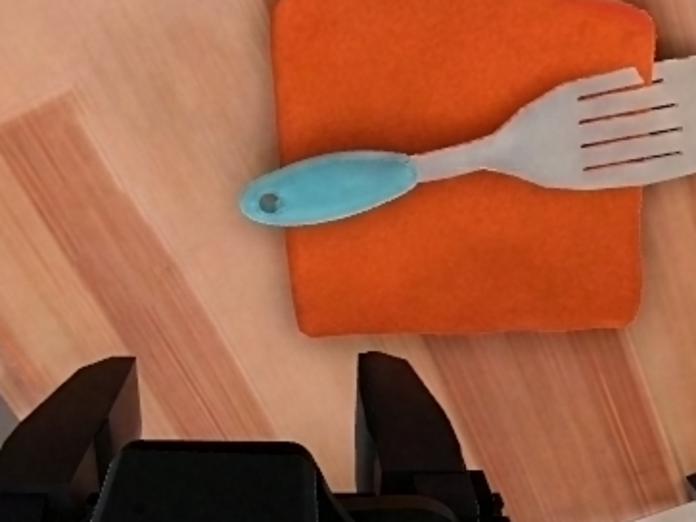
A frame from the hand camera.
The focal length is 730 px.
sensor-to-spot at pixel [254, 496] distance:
0.09m
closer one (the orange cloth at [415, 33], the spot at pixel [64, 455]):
the spot at pixel [64, 455]
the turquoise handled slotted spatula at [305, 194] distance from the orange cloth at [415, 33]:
0.05m
